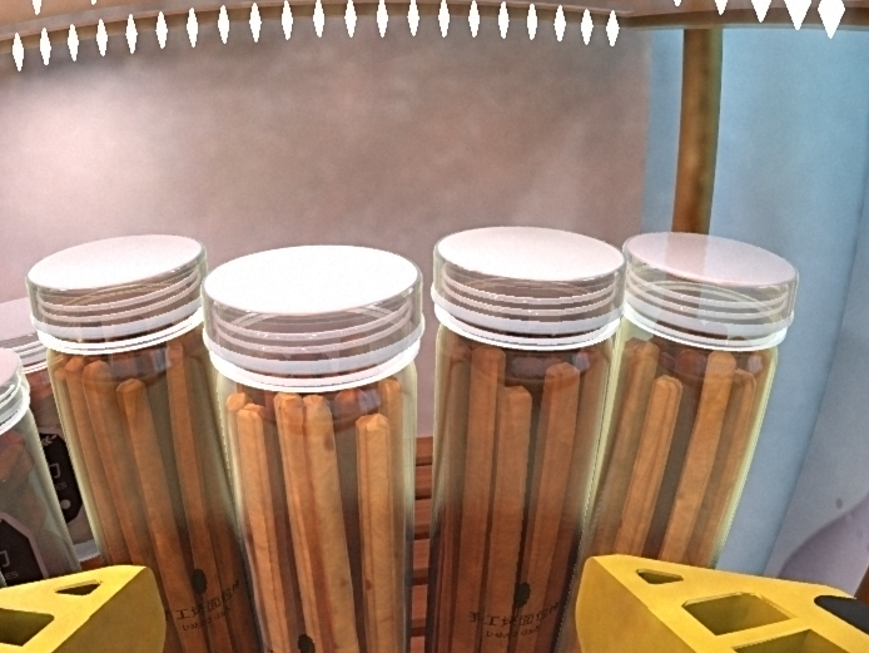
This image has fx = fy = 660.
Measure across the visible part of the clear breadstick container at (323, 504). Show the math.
True size ≈ 4.9 cm
Edges: (245, 571), (412, 563)
Size in the image = sqrt((412 - 245)^2 + (571 - 563)^2) = 167 px
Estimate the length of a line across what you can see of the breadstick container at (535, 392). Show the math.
True size ≈ 5.0 cm
Edges: (430, 521), (582, 533)
Size in the image = sqrt((582 - 430)^2 + (533 - 521)^2) = 152 px
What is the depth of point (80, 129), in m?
0.39
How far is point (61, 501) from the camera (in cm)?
32.3
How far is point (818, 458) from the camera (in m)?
0.56
